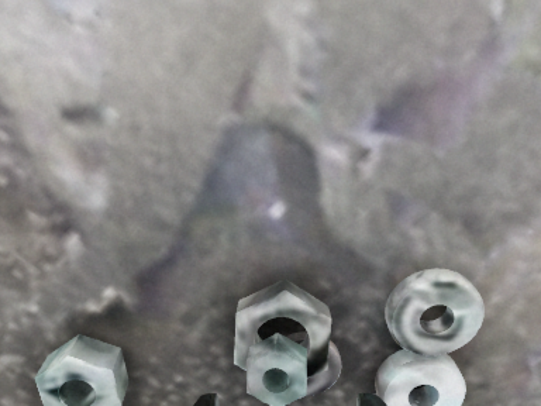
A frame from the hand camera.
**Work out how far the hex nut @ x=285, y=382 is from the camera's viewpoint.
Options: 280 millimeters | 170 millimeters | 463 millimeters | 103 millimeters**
103 millimeters

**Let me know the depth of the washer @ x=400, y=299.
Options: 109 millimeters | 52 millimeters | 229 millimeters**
109 millimeters

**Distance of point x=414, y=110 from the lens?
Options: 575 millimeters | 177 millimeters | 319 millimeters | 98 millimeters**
98 millimeters

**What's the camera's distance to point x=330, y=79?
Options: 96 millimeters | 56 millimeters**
96 millimeters

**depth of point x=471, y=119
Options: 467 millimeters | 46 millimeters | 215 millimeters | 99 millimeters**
99 millimeters

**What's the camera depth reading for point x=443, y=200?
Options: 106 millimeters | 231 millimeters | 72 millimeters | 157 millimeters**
106 millimeters

